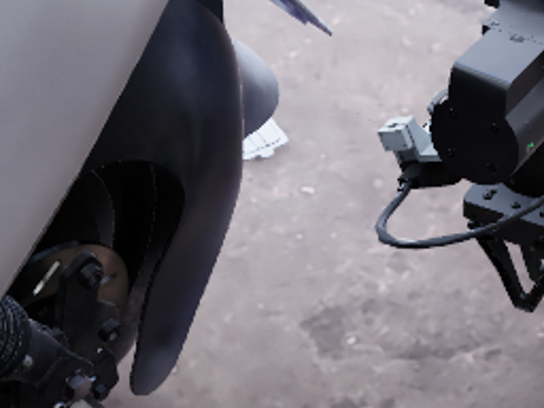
(1) What is the Euclidean distance between the surface at (542,88) and the surface at (468,75)? Report lengths in cm.
Solution: about 5.2 cm
(2) Tell me if the surface at (542,88) is nearer to the camera than 200 cm.
Solution: yes
(3) Which is further into the scene, the surface at (239,266) or the surface at (385,20)?
Solution: the surface at (385,20)
